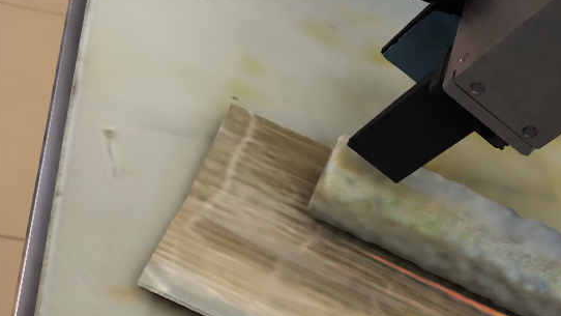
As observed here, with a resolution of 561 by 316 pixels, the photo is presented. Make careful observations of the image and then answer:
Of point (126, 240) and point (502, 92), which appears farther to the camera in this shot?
point (126, 240)

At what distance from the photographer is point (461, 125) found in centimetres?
40.2

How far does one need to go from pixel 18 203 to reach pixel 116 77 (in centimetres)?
116.3

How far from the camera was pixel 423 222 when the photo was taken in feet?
1.49

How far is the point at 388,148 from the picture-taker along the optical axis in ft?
1.40

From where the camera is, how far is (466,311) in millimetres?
476

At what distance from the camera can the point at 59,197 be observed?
1.527 feet

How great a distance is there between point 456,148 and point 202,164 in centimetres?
16.5

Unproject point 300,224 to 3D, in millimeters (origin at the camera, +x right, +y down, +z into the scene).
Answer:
(10, 33, 481)

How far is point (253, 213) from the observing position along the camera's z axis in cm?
47.8

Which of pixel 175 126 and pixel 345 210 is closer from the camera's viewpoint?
pixel 345 210

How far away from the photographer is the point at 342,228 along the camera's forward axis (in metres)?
0.48

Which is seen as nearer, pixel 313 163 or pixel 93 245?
pixel 93 245

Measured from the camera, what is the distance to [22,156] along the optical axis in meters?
1.71

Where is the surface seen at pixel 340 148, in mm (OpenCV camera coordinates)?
(29, -5, 465)

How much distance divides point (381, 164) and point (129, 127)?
14.9 centimetres

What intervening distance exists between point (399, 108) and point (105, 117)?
0.583ft
